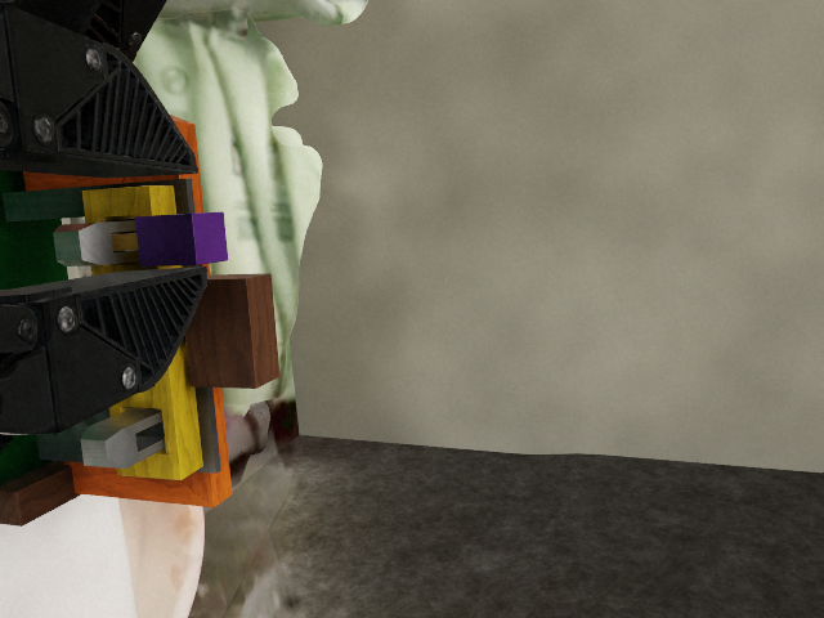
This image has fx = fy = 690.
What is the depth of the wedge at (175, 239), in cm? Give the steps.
True span ~ 3.3 cm
Endpoints: (112, 243), (226, 237)
Apparent span = sqrt((226 - 112)**2 + (243 - 237)**2) = 114 px
Depth = focal length * true span / apparent span = 690 * 3.3 / 114 = 20.0 cm
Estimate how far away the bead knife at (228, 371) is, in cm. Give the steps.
True span ~ 2.8 cm
Endpoints: (189, 375), (279, 368)
Apparent span = sqrt((279 - 189)**2 + (375 - 368)**2) = 90 px
Depth = focal length * true span / apparent span = 690 * 2.8 / 90 = 21.5 cm
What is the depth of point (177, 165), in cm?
17.4
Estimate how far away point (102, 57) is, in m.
0.143
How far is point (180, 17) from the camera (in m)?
1.058
